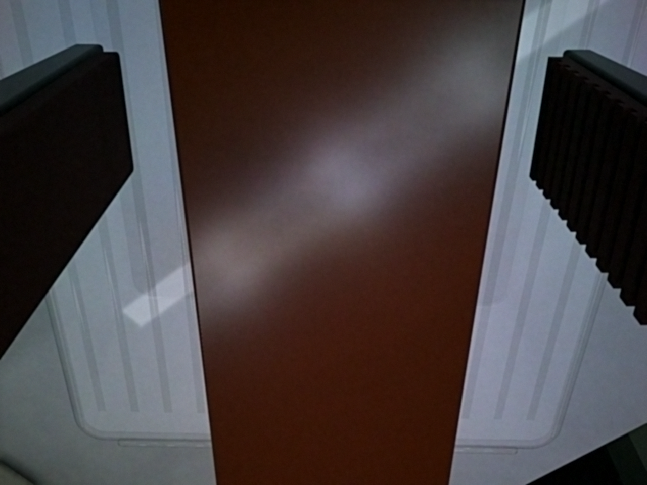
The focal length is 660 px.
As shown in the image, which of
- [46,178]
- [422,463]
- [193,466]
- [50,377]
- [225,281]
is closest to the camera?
[46,178]

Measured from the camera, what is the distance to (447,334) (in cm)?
11.2

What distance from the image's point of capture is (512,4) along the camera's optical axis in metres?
0.084

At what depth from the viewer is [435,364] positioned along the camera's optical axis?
115 mm

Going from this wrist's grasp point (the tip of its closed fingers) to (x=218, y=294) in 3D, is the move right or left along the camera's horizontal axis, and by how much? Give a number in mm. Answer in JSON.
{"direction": "left", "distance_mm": 19}

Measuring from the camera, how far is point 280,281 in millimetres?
106

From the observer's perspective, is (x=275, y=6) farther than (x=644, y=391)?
No

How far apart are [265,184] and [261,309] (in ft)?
0.076

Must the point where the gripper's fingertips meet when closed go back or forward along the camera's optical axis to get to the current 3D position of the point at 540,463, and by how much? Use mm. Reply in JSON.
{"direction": "forward", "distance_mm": 203}

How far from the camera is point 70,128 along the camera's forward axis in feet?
0.290

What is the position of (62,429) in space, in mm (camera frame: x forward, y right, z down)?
(312, -123, 88)

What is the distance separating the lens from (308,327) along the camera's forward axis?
0.111m

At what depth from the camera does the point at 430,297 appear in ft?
0.354

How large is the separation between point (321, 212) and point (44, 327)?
0.719 ft

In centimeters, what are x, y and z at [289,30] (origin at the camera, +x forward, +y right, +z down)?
(8.5, -0.4, -2.7)

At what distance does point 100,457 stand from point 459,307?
0.879ft

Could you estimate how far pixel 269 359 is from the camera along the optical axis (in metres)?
0.115

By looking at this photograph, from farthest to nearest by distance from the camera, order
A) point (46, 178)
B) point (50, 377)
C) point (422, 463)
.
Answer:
point (50, 377), point (422, 463), point (46, 178)

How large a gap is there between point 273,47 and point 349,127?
0.049 feet

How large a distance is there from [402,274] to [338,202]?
0.016m

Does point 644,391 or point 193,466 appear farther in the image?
point 193,466

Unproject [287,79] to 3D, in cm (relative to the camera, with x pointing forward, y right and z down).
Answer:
(8.9, -0.5, -2.2)

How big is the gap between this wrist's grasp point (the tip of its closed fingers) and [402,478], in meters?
0.074

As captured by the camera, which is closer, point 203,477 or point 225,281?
point 225,281

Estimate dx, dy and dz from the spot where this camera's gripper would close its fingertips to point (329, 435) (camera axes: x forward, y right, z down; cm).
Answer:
(0.4, -0.1, 6.1)

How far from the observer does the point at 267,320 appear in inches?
4.35

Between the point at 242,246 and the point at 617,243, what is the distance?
0.174ft
